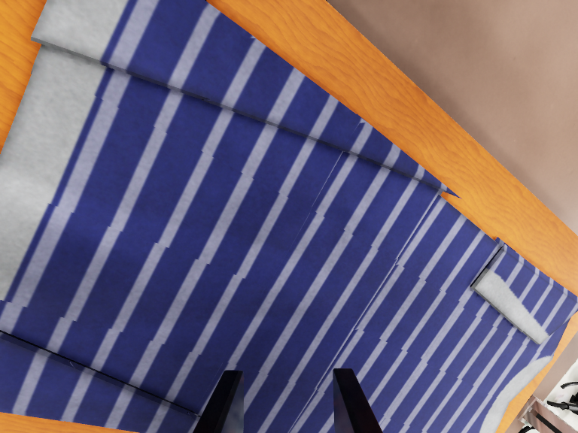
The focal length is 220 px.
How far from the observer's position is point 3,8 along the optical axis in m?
0.105

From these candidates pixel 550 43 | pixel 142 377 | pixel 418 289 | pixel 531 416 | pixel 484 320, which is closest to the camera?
pixel 142 377

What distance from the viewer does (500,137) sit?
278mm

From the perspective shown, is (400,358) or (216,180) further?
(400,358)

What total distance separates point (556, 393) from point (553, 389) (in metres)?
0.016

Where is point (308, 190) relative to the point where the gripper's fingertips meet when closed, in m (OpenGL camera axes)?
(0.013, 0.083, -0.071)

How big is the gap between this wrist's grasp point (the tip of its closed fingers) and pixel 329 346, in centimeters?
11.2

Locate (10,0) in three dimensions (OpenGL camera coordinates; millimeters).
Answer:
(-133, 104, -105)

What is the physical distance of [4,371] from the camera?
0.420ft

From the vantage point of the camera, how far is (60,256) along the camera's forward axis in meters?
0.126

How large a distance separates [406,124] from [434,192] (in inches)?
2.21

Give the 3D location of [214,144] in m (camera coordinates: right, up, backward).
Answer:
(-0.045, 0.043, -0.131)

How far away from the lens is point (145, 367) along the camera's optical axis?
0.149 meters

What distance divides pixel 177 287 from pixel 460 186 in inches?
8.87

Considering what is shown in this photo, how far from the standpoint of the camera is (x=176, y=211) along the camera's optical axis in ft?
0.441

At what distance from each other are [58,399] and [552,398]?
737 millimetres

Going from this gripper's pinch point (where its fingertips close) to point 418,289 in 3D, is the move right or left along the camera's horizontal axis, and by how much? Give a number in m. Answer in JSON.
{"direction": "right", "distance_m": 0.108}

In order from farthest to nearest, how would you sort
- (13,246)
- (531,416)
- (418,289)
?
(531,416) > (418,289) > (13,246)

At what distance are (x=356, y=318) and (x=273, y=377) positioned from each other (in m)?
0.080

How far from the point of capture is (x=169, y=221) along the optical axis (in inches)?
5.30

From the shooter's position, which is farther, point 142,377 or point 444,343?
point 444,343

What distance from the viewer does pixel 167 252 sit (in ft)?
0.452

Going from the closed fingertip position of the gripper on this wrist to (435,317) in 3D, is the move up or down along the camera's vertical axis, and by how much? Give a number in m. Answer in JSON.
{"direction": "down", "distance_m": 0.024}

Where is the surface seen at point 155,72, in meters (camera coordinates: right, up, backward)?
(-0.070, 0.075, -0.115)

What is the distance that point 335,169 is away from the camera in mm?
150

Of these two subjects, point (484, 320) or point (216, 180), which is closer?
point (216, 180)

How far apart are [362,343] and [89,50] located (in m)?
0.257
